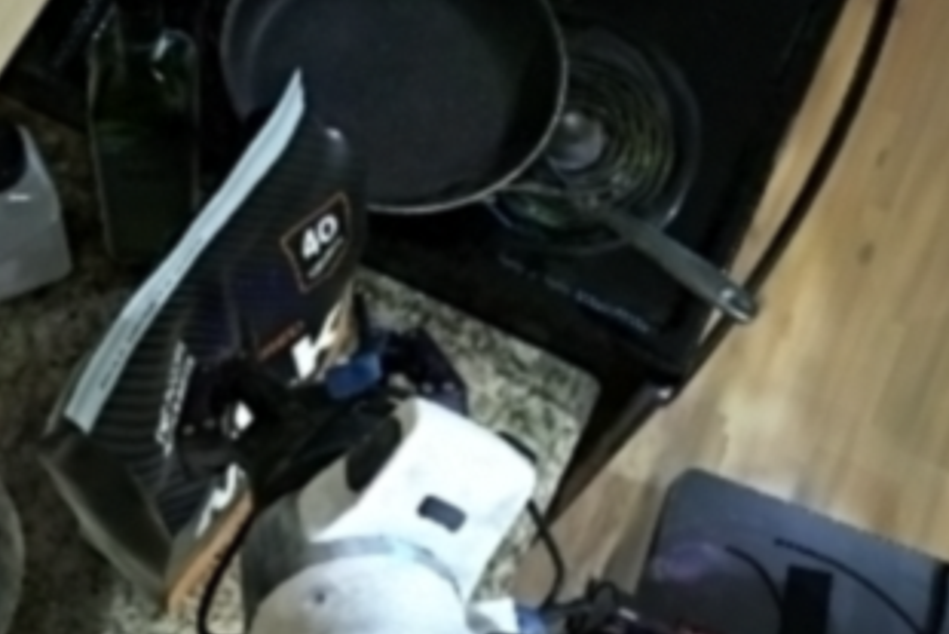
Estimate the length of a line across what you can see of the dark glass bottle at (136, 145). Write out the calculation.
Physical span ≈ 7.3 cm
Edges: (92, 145), (195, 145)
Apparent span = 195 - 92 = 103 px
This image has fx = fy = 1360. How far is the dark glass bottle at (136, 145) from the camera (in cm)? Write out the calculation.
Distance from the camera = focal length × physical span / apparent span = 1360 × 7.3 / 103 = 96.4 cm
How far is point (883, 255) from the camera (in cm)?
222.7
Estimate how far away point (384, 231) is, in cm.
109.7
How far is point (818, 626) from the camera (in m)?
1.204
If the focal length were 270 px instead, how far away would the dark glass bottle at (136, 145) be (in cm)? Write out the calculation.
Distance from the camera = focal length × physical span / apparent span = 270 × 7.3 / 103 = 19.1 cm
